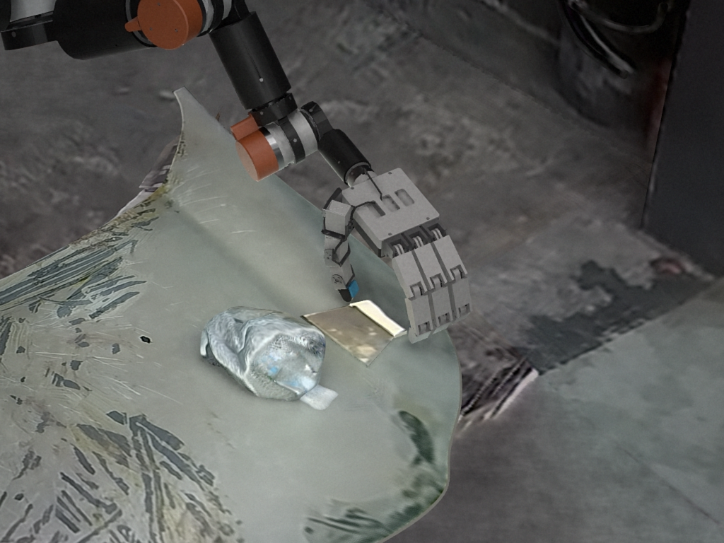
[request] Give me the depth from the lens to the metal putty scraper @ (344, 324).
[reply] 3.82m
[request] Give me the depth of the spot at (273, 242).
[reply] 3.98m
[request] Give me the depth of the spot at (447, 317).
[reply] 3.79m
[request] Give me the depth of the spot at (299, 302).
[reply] 3.85m
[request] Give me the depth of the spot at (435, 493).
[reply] 3.59m
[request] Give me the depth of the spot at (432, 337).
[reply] 3.87m
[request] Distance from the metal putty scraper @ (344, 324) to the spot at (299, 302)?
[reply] 0.08m
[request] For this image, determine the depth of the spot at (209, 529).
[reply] 3.42m
